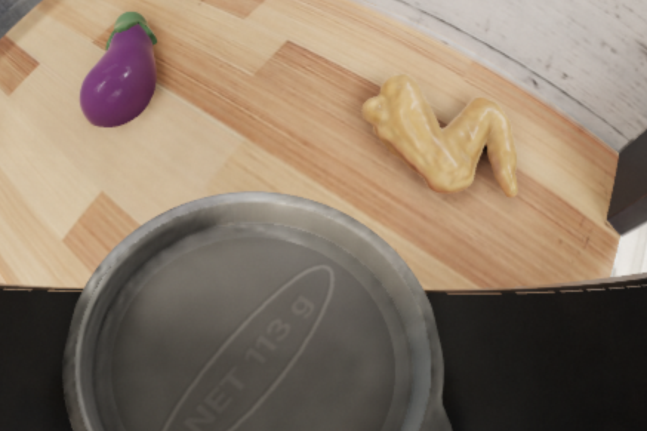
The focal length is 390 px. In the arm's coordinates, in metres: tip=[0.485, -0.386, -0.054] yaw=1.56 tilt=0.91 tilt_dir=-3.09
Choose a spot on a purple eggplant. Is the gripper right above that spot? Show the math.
Purple eggplant: pixel (113, 89)
Where the gripper would land: (255, 317)
Error right in the picture ≈ -0.074 m
Error up in the picture ≈ 0.104 m
Picture right, in the arm's axes = (cos(yaw), sin(yaw)) = (cos(1.56), sin(1.56)) = (0.011, 1.000)
Picture up, in the arm's axes = (-sin(yaw), cos(yaw)) = (-1.000, 0.011)
Move = error right × picture right + error up × picture up = -0.074 × (0.011, 1.000) + 0.104 × (-1.000, 0.011) = (-0.105, -0.073) m
New position = tip + move = (0.485, -0.386) + (-0.105, -0.073) = (0.380, -0.459) m
Distance to move = √((-0.105)² + (-0.073)²) = 0.128 m
Lined up (within 0.02 m)? 0.128 ≥ 0.02, so no
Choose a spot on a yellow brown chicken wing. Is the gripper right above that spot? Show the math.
Yellow brown chicken wing: pixel (444, 162)
Where the gripper would land: (255, 317)
Error right in the picture ≈ 0.069 m
Error up in the picture ≈ 0.058 m
Picture right, in the arm's axes = (cos(yaw), sin(yaw)) = (cos(1.56), sin(1.56)) = (0.011, 1.000)
Picture up, in the arm's axes = (-sin(yaw), cos(yaw)) = (-1.000, 0.011)
Move = error right × picture right + error up × picture up = 0.069 × (0.011, 1.000) + 0.058 × (-1.000, 0.011) = (-0.057, 0.070) m
New position = tip + move = (0.485, -0.386) + (-0.057, 0.070) = (0.428, -0.316) m
Distance to move = √((-0.057)² + 0.070²) = 0.090 m
Lined up (within 0.02 m)? 0.090 ≥ 0.02, so no
